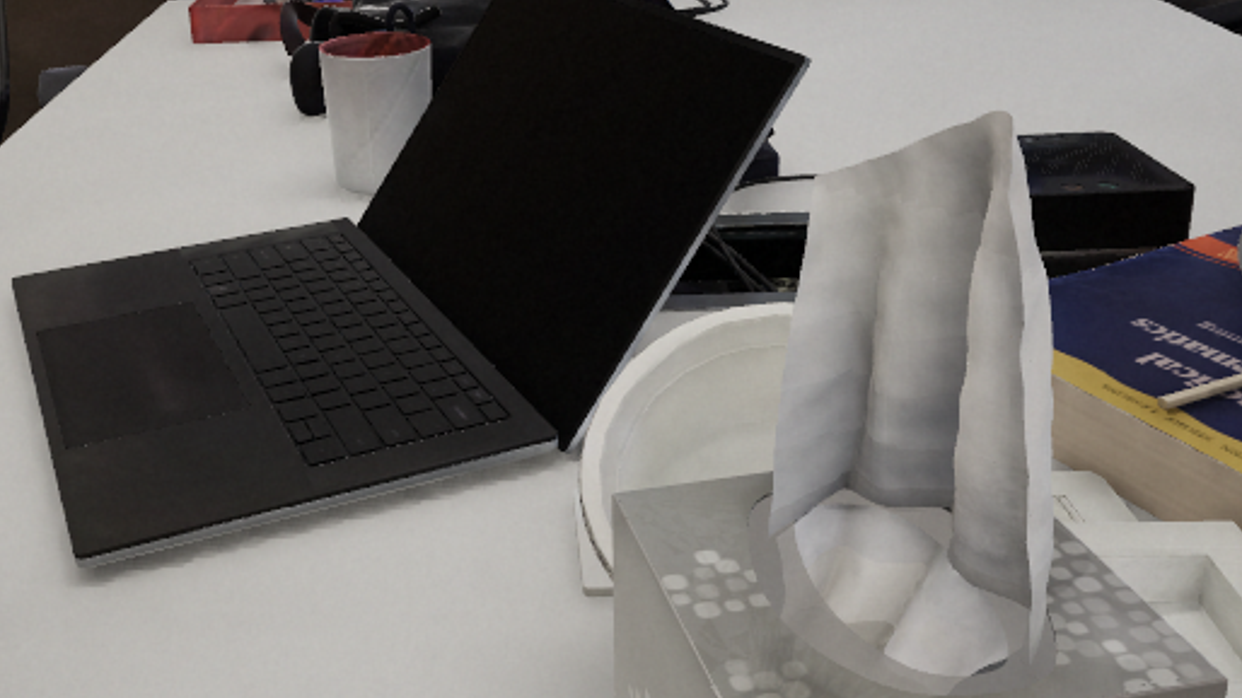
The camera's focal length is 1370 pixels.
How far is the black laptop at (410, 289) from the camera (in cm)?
64.3
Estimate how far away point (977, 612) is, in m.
0.343
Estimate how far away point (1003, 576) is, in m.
0.330
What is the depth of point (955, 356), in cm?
33.4
